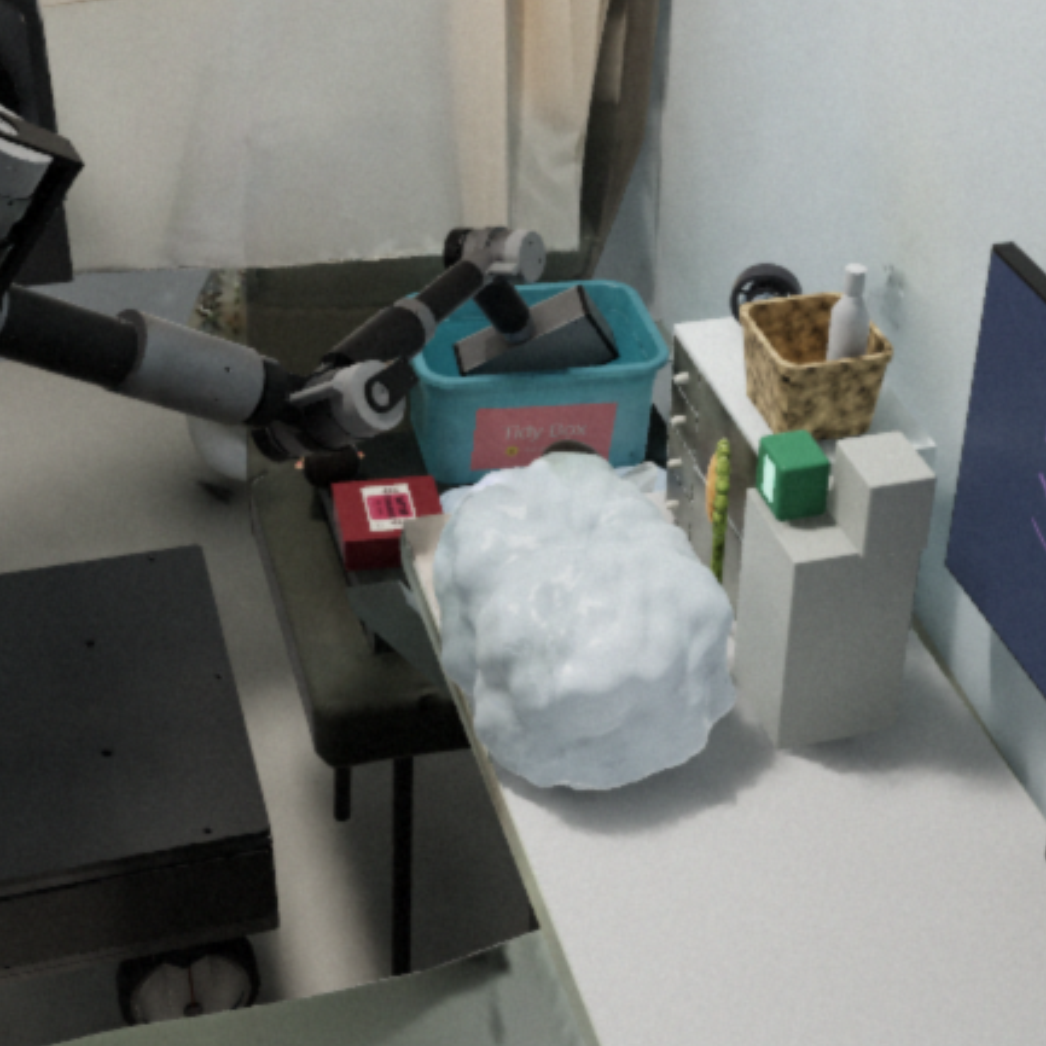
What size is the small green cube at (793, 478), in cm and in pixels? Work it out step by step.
Real size ≈ 6.5 cm
Endpoints: (793, 432), (793, 518)
Size in the image = 518 - 432 = 86 px
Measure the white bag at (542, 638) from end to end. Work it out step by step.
Real size ≈ 21.8 cm
Endpoints: (454, 681), (700, 562)
Size in the image = √((700 - 454)² + (681 - 562)²) = 273 px
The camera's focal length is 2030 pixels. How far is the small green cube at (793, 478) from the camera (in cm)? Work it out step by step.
Distance = focal length · real size / size in the image = 2030 · 6.5 / 86 = 153.4 cm
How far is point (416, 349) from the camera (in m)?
1.86
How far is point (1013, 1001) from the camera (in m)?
1.35
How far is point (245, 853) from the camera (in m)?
2.01
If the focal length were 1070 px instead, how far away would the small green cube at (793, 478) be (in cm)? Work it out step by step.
Distance = focal length · real size / size in the image = 1070 · 6.5 / 86 = 80.9 cm
